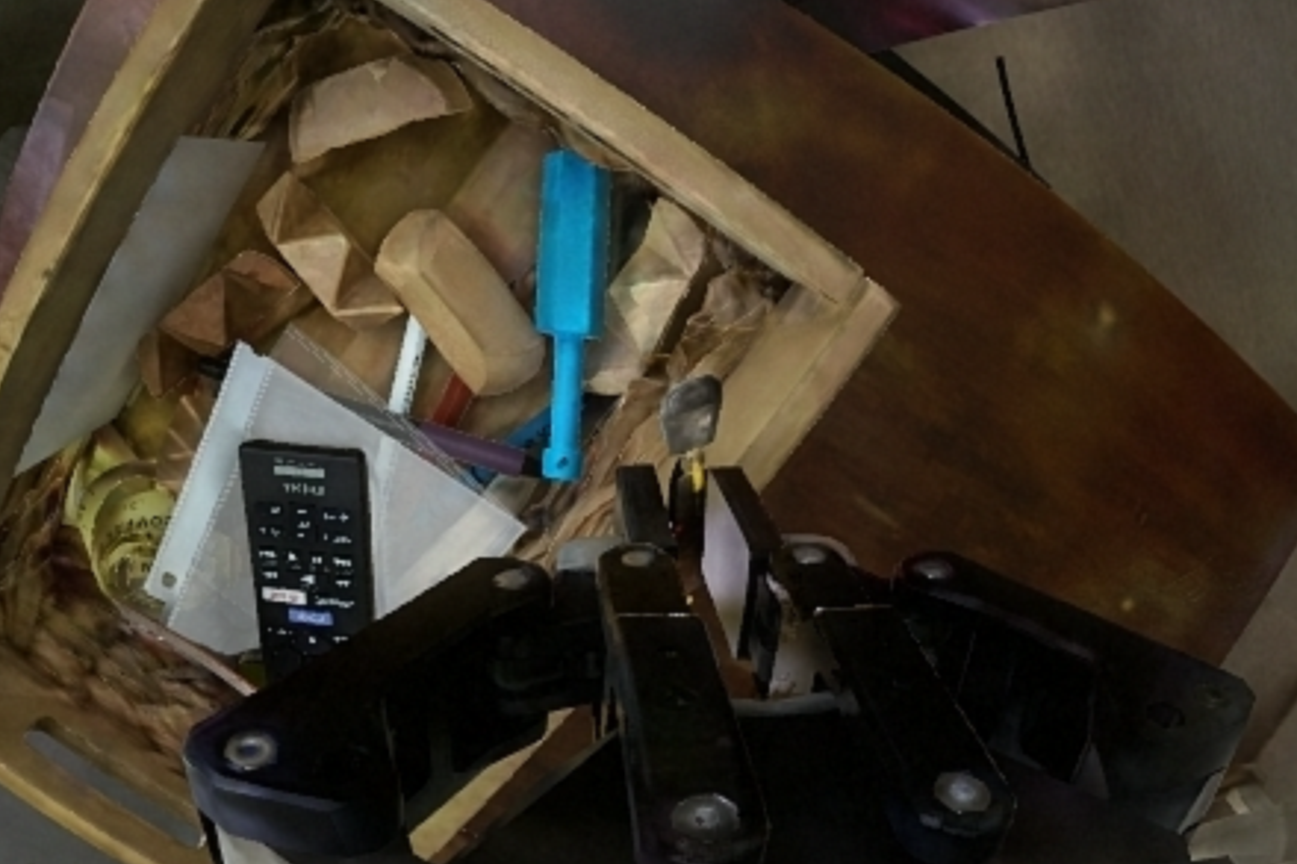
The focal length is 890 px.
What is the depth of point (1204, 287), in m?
0.89
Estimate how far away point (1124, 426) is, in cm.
34.2
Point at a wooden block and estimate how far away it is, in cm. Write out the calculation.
Position in the image: (496, 325)
Edge pixels: (397, 224), (524, 381)
Size in the image = sqrt((524 - 397)^2 + (381 - 224)^2) = 202 px
Actual size ≈ 7.0 cm
Distance = focal length * actual size / size in the image = 890 * 7.0 / 202 = 30.8 cm
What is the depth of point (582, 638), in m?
0.12
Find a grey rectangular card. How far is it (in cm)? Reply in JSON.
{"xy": [148, 260], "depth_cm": 26.8}
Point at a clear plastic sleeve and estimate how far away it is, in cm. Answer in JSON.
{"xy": [417, 541], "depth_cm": 29.9}
